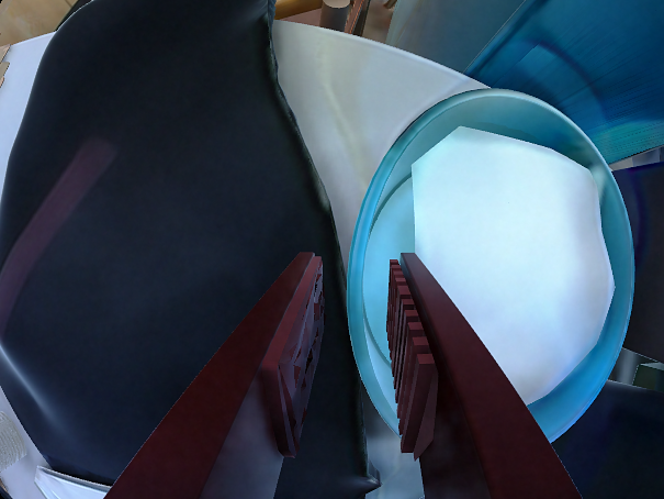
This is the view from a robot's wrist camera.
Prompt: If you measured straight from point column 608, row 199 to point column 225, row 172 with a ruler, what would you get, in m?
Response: roughly 0.18 m

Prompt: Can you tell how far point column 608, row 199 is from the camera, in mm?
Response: Roughly 94 mm.

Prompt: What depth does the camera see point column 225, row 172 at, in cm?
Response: About 11 cm.

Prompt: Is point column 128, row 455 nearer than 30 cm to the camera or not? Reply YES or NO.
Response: YES

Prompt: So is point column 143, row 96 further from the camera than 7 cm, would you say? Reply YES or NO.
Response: YES

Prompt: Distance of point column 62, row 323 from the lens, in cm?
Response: About 9 cm.

